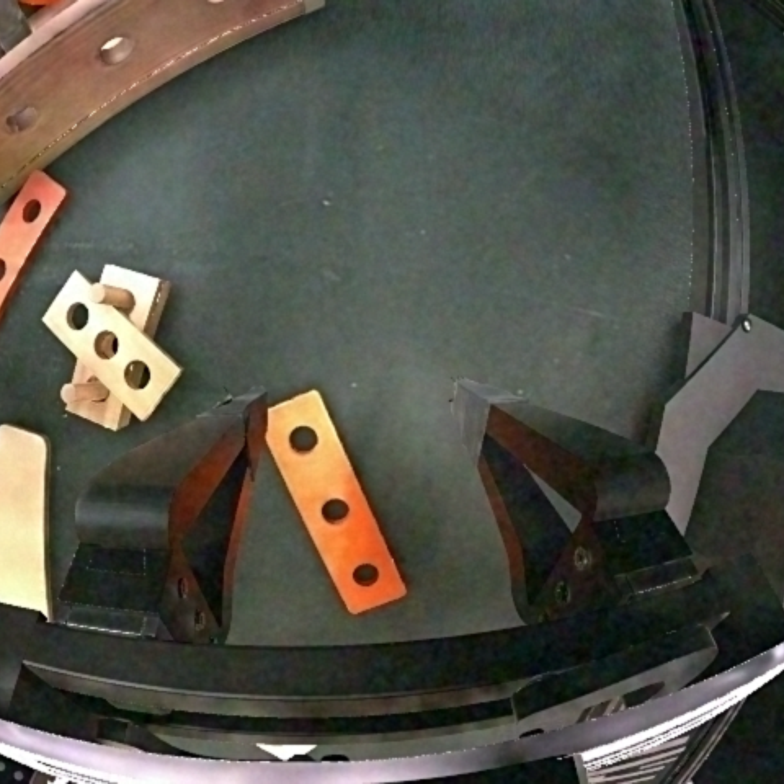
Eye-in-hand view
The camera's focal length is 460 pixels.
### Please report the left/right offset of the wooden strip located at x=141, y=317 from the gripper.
3.5 inches to the left

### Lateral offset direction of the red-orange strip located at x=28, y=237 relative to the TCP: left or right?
left

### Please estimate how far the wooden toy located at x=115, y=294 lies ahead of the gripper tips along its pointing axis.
1.7 inches

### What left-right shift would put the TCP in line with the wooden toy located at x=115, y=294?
3.7 inches to the left

